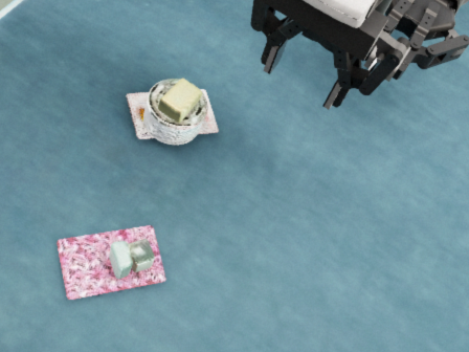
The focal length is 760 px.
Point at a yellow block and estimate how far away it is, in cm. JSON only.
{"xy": [173, 100], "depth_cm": 72.2}
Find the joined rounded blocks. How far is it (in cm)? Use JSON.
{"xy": [138, 261], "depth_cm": 65.5}
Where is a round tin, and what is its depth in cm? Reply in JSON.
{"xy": [166, 135], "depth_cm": 74.1}
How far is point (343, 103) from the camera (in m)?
0.860
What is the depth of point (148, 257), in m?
0.659
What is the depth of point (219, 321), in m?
0.671
